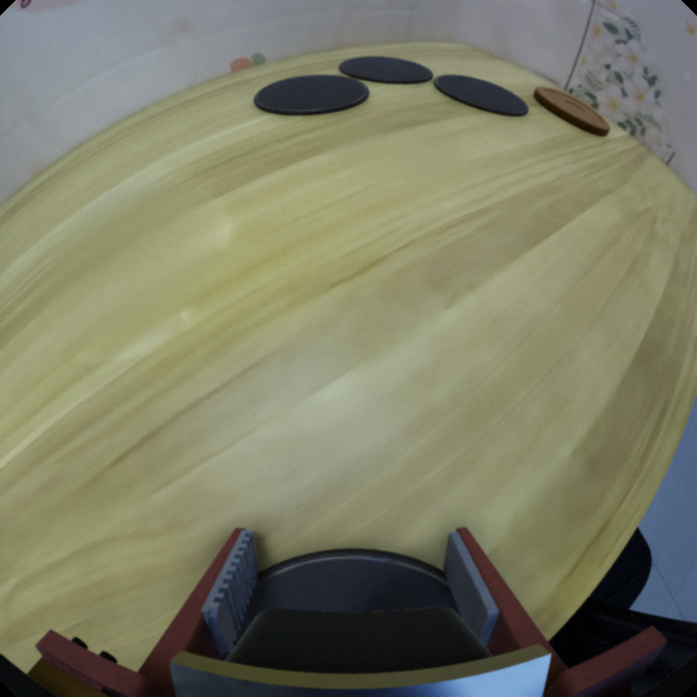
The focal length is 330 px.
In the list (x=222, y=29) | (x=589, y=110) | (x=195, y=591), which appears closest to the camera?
(x=195, y=591)

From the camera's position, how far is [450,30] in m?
0.387

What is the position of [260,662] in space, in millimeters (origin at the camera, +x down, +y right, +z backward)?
(25, -7, -17)

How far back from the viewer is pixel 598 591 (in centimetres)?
39.6

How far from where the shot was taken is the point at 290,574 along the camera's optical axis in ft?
0.316

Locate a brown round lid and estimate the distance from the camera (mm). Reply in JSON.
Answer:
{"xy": [574, 117], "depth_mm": 256}

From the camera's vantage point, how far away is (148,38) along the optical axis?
0.663 feet

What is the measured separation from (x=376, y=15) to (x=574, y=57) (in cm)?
31.2

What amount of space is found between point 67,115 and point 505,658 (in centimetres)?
47.8

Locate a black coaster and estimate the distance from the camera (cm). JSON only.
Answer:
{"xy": [305, 99], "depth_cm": 23.7}

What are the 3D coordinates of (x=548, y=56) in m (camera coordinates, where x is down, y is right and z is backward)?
(-0.469, 0.322, -0.315)

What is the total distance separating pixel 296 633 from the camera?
0.023 metres

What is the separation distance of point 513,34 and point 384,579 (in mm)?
710

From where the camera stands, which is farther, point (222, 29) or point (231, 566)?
point (222, 29)

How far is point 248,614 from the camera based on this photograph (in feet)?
0.289

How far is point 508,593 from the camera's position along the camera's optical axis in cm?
6.3

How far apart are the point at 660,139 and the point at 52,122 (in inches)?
31.15

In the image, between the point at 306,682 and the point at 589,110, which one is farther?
the point at 589,110

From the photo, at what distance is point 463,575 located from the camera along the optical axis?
0.261ft
